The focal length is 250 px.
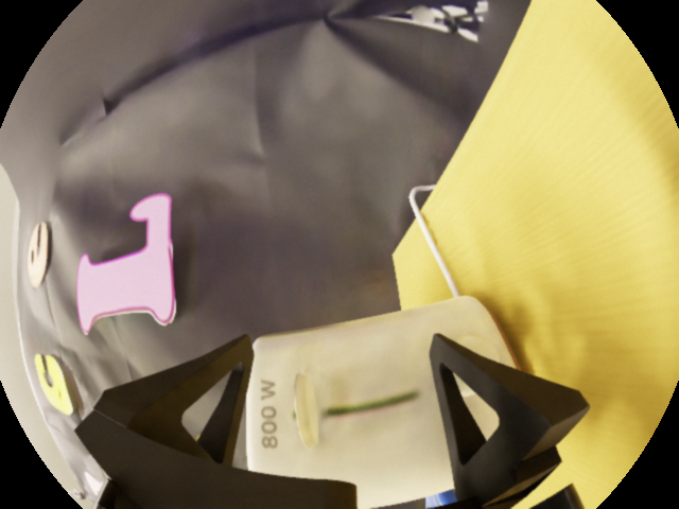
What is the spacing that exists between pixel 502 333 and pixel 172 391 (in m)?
0.168

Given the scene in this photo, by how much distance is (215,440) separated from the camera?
0.074 m

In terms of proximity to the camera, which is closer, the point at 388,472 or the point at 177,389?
the point at 177,389

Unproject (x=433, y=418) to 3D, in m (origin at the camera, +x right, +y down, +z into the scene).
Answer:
(0.046, 0.080, 0.097)

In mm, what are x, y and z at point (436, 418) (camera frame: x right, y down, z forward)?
(47, 80, 97)

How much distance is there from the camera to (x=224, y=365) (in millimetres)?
83

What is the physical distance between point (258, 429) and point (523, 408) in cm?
11.8

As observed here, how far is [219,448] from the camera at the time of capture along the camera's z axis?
0.071 meters

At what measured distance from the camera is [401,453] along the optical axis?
0.288 ft

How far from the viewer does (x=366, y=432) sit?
0.097 m

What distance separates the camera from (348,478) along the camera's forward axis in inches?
3.25

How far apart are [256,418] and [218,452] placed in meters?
0.037

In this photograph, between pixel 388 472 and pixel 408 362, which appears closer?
pixel 388 472

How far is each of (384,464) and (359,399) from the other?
0.037 meters

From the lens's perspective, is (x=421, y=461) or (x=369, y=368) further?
(x=369, y=368)

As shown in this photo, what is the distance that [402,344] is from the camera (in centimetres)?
12.9

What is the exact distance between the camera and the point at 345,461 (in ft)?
0.289

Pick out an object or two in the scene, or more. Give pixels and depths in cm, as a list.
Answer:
- white toaster cord (449,280): 20.4 cm
